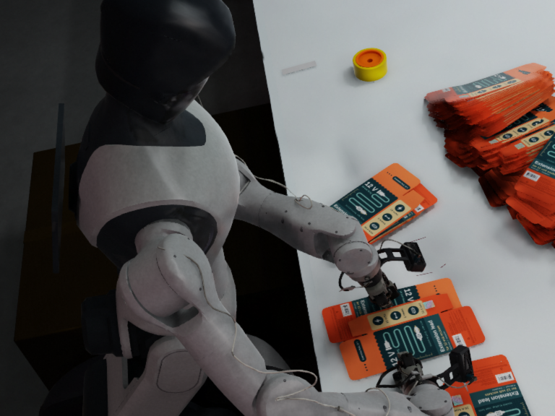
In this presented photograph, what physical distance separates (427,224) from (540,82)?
49.8 centimetres

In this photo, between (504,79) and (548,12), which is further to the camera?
(548,12)

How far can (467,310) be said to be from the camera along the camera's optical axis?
1912 millimetres

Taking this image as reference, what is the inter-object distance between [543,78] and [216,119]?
116.8cm

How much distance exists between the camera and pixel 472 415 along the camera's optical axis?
68.84 inches

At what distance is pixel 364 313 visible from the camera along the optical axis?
1957 millimetres

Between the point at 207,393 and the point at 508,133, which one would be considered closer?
the point at 508,133

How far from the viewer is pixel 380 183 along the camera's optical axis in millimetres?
2186

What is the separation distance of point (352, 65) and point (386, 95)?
0.175 meters

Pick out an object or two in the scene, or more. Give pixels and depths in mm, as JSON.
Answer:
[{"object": "flat orange box", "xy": [373, 202], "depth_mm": 2147}]

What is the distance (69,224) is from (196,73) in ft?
5.137

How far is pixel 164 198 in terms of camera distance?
1.425 m

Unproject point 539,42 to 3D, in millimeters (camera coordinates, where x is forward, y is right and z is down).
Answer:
(2477, 743, -468)

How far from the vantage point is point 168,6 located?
1266 mm

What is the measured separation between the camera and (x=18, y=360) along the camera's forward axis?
2915 millimetres

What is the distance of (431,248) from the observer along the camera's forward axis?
2.053m

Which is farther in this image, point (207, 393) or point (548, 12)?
point (548, 12)

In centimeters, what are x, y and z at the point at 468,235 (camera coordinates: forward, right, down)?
(206.0, 45.1, 6.4)
